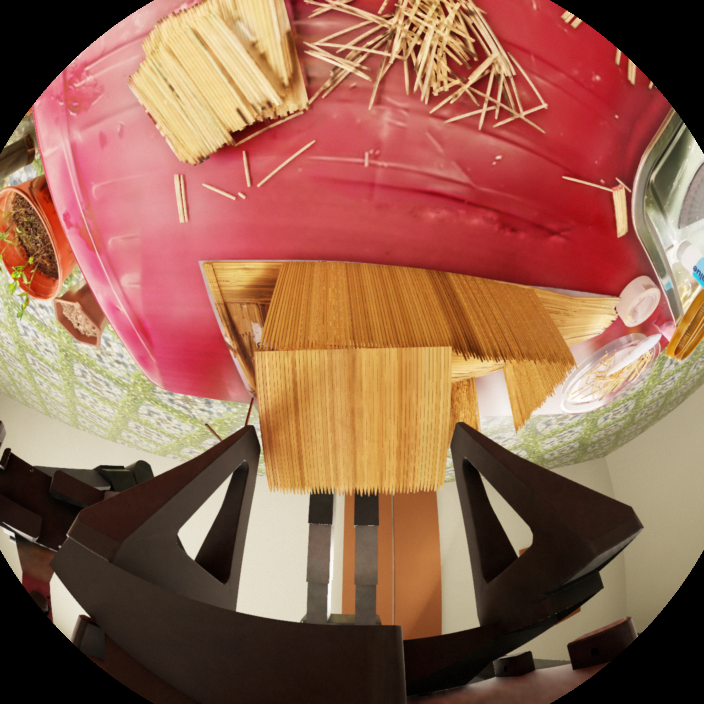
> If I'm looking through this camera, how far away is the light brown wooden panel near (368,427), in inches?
4.2 in
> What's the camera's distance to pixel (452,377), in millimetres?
232 mm
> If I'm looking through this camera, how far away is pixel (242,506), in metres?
0.086 m
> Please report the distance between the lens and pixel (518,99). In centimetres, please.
7.0 cm
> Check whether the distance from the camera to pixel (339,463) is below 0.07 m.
no
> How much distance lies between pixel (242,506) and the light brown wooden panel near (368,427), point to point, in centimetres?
5.8 cm
